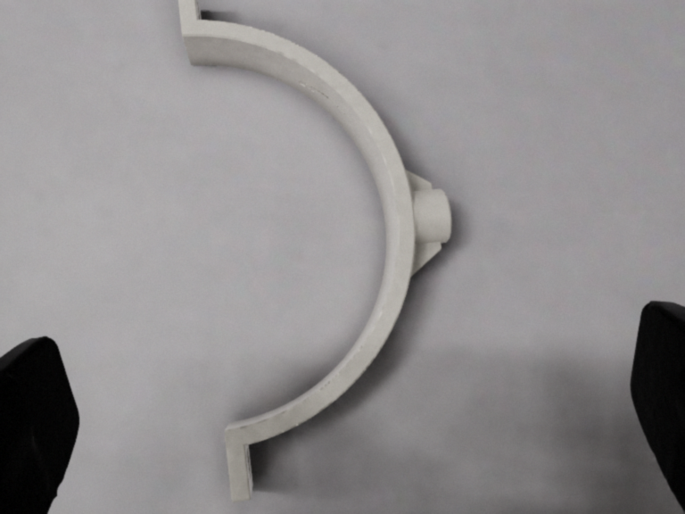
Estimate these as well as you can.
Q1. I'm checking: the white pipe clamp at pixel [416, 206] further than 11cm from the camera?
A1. yep

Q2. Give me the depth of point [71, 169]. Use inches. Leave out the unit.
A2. 7.9

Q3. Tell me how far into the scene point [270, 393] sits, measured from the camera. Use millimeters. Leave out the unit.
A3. 198

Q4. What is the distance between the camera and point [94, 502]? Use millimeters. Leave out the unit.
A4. 188

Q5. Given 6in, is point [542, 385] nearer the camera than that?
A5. nope

